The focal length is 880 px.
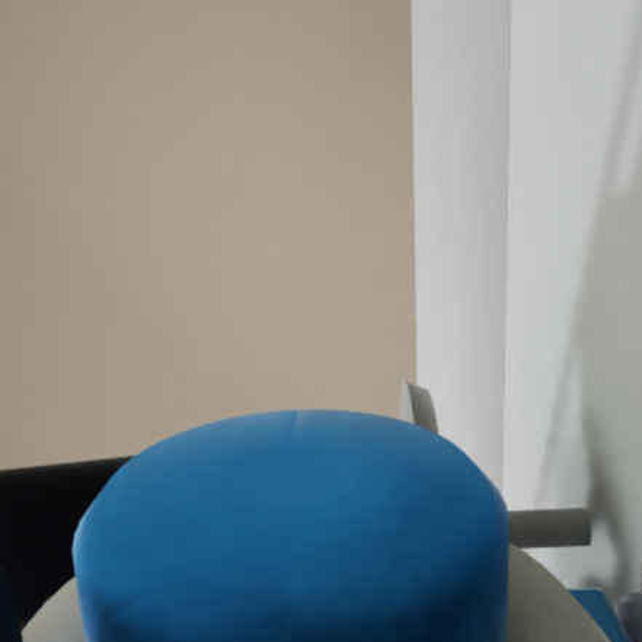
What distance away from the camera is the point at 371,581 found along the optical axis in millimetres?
102

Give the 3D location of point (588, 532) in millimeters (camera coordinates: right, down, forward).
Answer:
(84, 67, 272)

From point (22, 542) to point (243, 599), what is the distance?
17.8 cm

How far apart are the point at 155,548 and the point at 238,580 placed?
14mm

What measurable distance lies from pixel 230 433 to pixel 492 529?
0.047m

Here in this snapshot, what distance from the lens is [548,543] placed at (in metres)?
0.274

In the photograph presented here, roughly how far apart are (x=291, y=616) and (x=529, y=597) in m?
0.056

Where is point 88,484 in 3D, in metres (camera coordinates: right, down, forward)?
(-0.070, 0.050, 0.266)

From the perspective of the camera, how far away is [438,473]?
0.411ft

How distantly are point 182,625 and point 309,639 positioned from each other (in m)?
0.015

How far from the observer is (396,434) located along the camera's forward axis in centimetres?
13.9

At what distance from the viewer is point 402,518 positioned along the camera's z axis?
0.113 meters

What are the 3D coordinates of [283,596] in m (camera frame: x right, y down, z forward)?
(-0.004, 0.032, 0.100)

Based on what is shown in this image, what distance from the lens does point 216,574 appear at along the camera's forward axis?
103mm

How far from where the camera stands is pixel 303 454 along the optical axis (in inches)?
5.19

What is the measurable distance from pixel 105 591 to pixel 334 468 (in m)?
0.036

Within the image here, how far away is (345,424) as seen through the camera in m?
0.144

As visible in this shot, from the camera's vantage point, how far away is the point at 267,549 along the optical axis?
0.108 m
